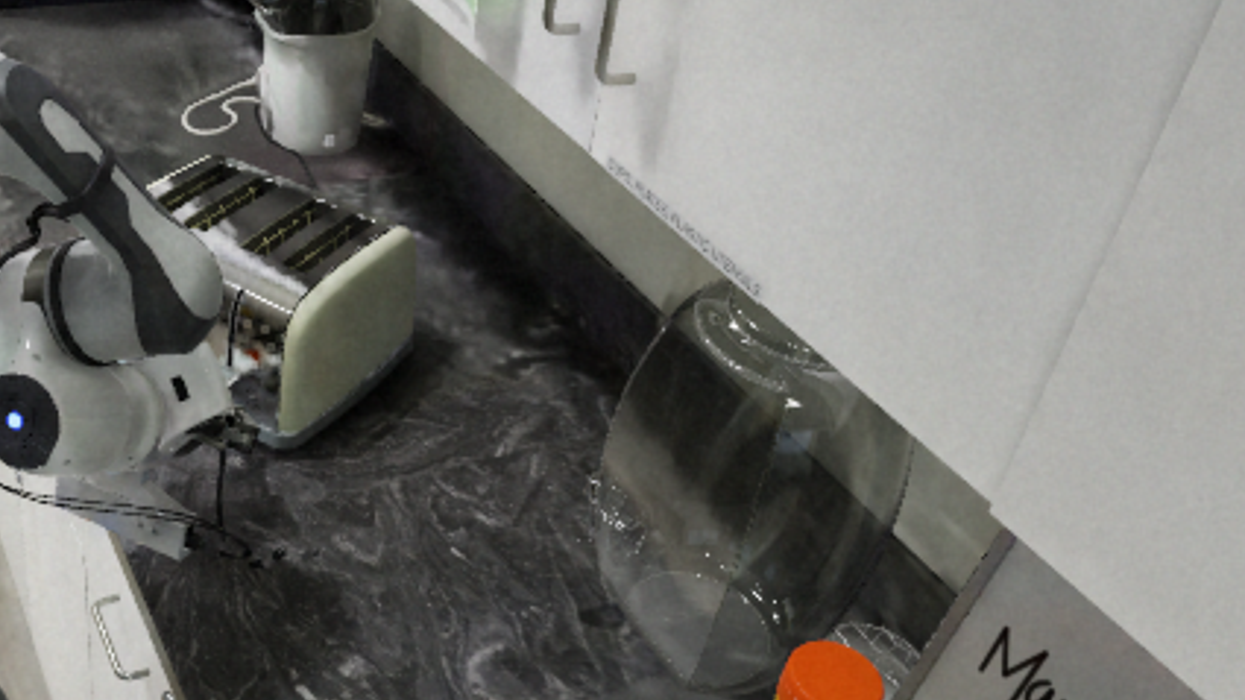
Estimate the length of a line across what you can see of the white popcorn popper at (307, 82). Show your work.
Actual size ~ 15.1 cm
Opposite edges: (255, 80), (365, 86)
Apparent size = sqrt((365 - 255)**2 + (86 - 80)**2) = 110 px
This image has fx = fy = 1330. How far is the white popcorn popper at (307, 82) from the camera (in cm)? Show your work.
Distance from the camera = focal length * actual size / apparent size = 1330 * 15.1 / 110 = 182.6 cm
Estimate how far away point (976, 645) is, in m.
1.019
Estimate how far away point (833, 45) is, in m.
0.702
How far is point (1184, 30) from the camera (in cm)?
52.7
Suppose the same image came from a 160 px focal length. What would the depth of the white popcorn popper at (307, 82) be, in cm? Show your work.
Distance from the camera = focal length * actual size / apparent size = 160 * 15.1 / 110 = 22.0 cm
